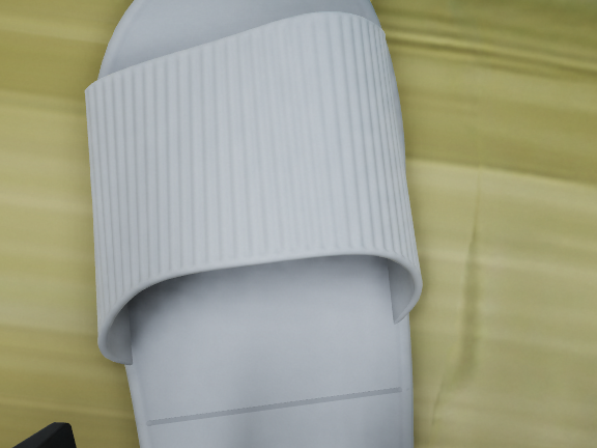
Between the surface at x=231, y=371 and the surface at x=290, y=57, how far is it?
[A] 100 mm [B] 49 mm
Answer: [A]
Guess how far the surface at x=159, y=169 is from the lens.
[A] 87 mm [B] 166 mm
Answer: [B]
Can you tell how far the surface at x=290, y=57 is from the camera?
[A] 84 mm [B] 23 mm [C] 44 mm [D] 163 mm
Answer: [D]
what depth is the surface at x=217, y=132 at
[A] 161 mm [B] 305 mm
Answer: [A]
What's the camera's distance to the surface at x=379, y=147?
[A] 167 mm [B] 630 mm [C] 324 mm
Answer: [A]
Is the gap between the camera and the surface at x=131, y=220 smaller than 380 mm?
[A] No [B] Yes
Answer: [B]
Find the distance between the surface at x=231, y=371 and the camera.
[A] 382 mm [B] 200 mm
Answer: [B]
